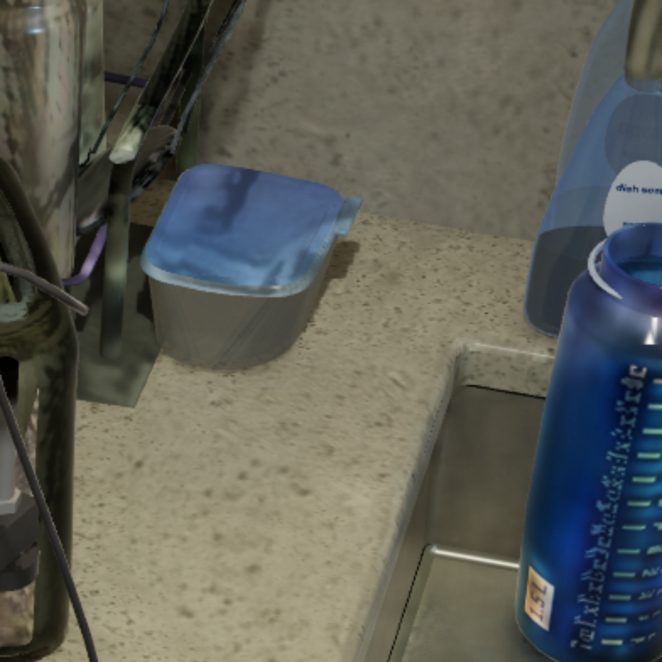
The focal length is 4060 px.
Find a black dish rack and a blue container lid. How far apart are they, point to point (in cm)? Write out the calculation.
Black dish rack: pixel (142, 119), depth ≈ 226.3 cm
Blue container lid: pixel (244, 255), depth ≈ 234.2 cm
Gap in the image plane ≈ 9.2 cm
Depth gap = 234.2 - 226.3 = 7.9 cm
Total distance = sqrt(gap in the image plane^2 + depth gap^2) = sqrt(9.2^2 + 7.9^2) = 12.1 cm
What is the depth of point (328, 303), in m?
2.43
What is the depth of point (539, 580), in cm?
239.3
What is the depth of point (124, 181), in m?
2.30
